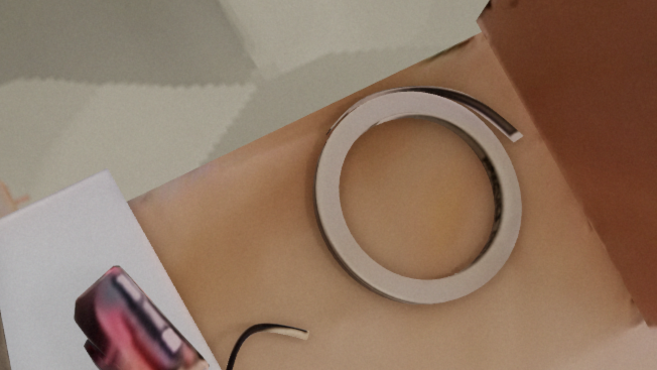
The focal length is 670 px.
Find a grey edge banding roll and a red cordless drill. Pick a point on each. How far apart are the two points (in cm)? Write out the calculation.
Grey edge banding roll: at (376, 281), depth ≈ 68.6 cm
Red cordless drill: at (152, 354), depth ≈ 53.6 cm
Difference across the image ≈ 19.2 cm
Depth difference = 68.6 - 53.6 = 15.0 cm
Straight-line distance = sqrt(difference across the image^2 + depth difference^2) = sqrt(19.2^2 + 15.0^2) = 24.4 cm
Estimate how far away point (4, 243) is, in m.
0.606
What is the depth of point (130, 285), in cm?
54.0
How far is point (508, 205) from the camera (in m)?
0.743
